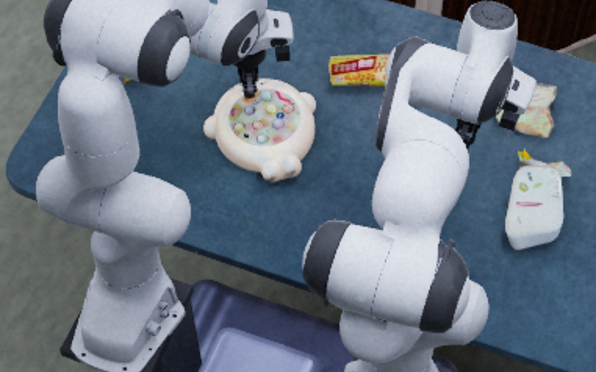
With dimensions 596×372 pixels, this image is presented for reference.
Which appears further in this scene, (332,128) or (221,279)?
(221,279)

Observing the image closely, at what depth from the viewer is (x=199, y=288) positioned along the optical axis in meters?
2.74

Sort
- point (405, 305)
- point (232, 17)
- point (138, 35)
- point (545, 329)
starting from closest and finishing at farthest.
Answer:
point (405, 305)
point (138, 35)
point (232, 17)
point (545, 329)

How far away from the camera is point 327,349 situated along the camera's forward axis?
8.765 feet

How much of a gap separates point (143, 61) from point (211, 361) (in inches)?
26.71

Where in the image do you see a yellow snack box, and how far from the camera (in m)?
(368, 66), 2.608 m

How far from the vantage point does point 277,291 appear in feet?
10.38

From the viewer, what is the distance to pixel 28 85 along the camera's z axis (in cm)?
353.9

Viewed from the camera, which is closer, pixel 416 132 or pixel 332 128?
pixel 416 132

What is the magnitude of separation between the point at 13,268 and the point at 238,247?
3.345 ft

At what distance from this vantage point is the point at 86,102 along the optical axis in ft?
5.86

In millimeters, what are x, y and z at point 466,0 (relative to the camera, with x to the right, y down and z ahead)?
(411, -452, 3058)

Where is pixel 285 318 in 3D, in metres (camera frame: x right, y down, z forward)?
(-0.027, 0.285, 2.714)

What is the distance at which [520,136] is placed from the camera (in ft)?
8.32

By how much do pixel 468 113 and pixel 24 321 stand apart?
164.0 cm

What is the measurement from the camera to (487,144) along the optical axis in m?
2.53

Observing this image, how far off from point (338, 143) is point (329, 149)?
2.4 centimetres

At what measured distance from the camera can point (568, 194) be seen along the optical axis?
245.7cm
